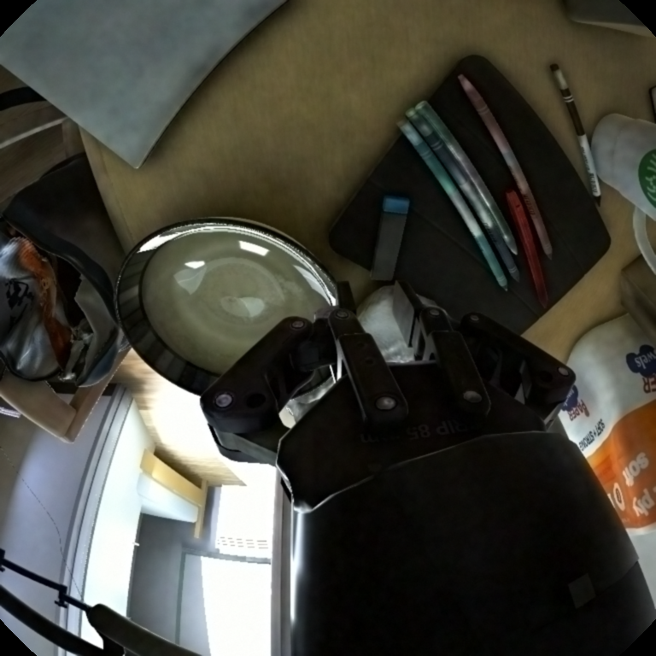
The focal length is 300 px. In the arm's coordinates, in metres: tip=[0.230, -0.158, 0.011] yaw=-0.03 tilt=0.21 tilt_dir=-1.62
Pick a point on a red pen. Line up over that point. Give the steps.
Red pen: pixel (520, 219)
Going straight down, the gripper lands at: (357, 237)
Gap right in the picture: about 0.132 m
Gap up in the picture: about 0.030 m
Picture right, in the arm's axes = (cos(yaw), sin(yaw)) = (cos(-0.03), sin(-0.03)) = (1.000, -0.030)
Picture up, in the arm's axes = (-sin(yaw), cos(yaw)) = (0.030, 1.000)
Move = gap right * picture right + gap up * picture up = 0.132 * (1.000, -0.030) + 0.030 * (0.030, 1.000) = (0.133, 0.026) m
Target = tip + move = (0.230, -0.158) + (0.133, 0.026) = (0.363, -0.132) m
Length of the move = sqrt(0.133^2 + 0.026^2) = 0.136 m
Already lined up (within 0.02 m)? 0.136 >= 0.02, so no
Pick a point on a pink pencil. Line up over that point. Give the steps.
Pink pencil: pixel (514, 166)
Going straight down, the gripper lands at: (357, 237)
Gap right in the picture: about 0.115 m
Gap up in the picture: about 0.072 m
Picture right, in the arm's axes = (cos(yaw), sin(yaw)) = (cos(-0.03), sin(-0.03)) = (1.000, -0.030)
Picture up, in the arm's axes = (-sin(yaw), cos(yaw)) = (0.030, 1.000)
Move = gap right * picture right + gap up * picture up = 0.115 * (1.000, -0.030) + 0.072 * (0.030, 1.000) = (0.117, 0.069) m
Target = tip + move = (0.230, -0.158) + (0.117, 0.069) = (0.347, -0.089) m
Length of the move = sqrt(0.117^2 + 0.069^2) = 0.136 m
Already lined up (within 0.02 m)? 0.136 >= 0.02, so no
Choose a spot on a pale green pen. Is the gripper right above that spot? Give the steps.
Pale green pen: pixel (479, 184)
Going straight down, the gripper lands at: (357, 237)
Gap right in the picture: about 0.086 m
Gap up in the picture: about 0.053 m
Picture right, in the arm's axes = (cos(yaw), sin(yaw)) = (cos(-0.03), sin(-0.03)) = (1.000, -0.030)
Picture up, in the arm's axes = (-sin(yaw), cos(yaw)) = (0.030, 1.000)
Move = gap right * picture right + gap up * picture up = 0.086 * (1.000, -0.030) + 0.053 * (0.030, 1.000) = (0.088, 0.050) m
Target = tip + move = (0.230, -0.158) + (0.088, 0.050) = (0.318, -0.108) m
Length of the move = sqrt(0.088^2 + 0.050^2) = 0.101 m
Lined up (within 0.02 m)? 0.101 >= 0.02, so no
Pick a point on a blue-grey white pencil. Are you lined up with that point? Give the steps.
Blue-grey white pencil: pixel (444, 158)
Going straight down, the gripper lands at: (357, 237)
Gap right in the picture: about 0.057 m
Gap up in the picture: about 0.068 m
Picture right, in the arm's axes = (cos(yaw), sin(yaw)) = (cos(-0.03), sin(-0.03)) = (1.000, -0.030)
Picture up, in the arm's axes = (-sin(yaw), cos(yaw)) = (0.030, 1.000)
Move = gap right * picture right + gap up * picture up = 0.057 * (1.000, -0.030) + 0.068 * (0.030, 1.000) = (0.059, 0.066) m
Target = tip + move = (0.230, -0.158) + (0.059, 0.066) = (0.289, -0.092) m
Length of the move = sqrt(0.059^2 + 0.066^2) = 0.089 m
Lined up (within 0.02 m)? 0.089 >= 0.02, so no
